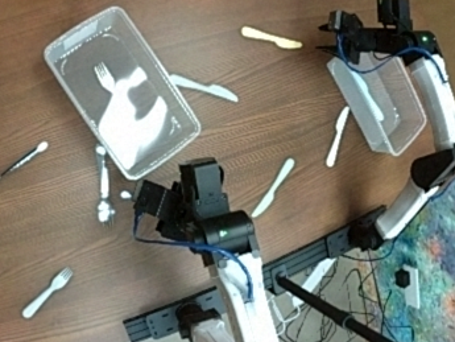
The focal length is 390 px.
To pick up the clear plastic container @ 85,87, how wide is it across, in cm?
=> 18.5 cm.
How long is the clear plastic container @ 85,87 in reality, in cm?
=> 32.2 cm.
